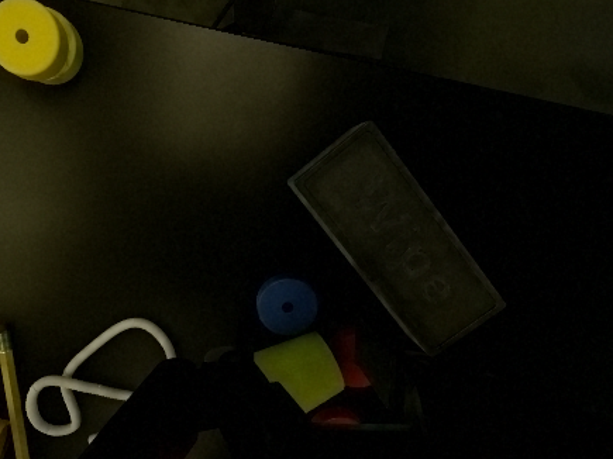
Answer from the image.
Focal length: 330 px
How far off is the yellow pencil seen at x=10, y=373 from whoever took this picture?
about 16.9 centimetres

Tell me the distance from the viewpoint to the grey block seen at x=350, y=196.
about 18.1 centimetres

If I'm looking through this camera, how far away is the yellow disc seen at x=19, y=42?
about 13.5 centimetres

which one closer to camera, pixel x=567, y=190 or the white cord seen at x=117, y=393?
the white cord seen at x=117, y=393

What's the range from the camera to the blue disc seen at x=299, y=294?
about 19.8 centimetres

